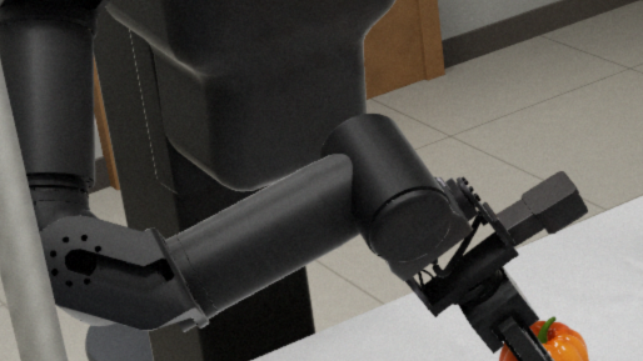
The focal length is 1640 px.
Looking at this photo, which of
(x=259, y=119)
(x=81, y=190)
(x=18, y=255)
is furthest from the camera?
(x=259, y=119)

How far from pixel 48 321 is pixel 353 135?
64.2cm

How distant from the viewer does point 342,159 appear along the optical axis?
4.555ft

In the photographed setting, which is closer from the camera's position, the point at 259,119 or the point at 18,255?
the point at 18,255

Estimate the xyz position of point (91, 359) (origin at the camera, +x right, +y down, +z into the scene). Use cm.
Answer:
(-33.5, 26.2, 241.4)

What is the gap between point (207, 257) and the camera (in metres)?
1.364

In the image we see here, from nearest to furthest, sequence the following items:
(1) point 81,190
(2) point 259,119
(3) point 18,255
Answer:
(3) point 18,255
(1) point 81,190
(2) point 259,119

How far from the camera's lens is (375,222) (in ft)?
4.407

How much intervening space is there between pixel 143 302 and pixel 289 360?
1.569 ft

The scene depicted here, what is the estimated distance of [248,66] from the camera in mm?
1568

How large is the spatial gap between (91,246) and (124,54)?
0.506 m

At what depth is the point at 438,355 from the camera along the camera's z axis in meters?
1.747

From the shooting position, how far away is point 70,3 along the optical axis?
1.421 metres

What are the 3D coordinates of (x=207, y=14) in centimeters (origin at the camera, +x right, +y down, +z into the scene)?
(-10.5, -15.3, 151.1)

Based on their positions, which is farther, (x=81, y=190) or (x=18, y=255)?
(x=81, y=190)

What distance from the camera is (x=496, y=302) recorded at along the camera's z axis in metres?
1.484

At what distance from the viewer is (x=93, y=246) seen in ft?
4.379

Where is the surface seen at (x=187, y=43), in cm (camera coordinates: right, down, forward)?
(-12.4, -12.8, 152.7)

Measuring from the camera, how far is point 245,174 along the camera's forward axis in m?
1.629

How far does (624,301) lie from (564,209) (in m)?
0.362

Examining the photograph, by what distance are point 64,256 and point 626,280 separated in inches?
29.59

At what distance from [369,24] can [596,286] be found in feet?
1.423
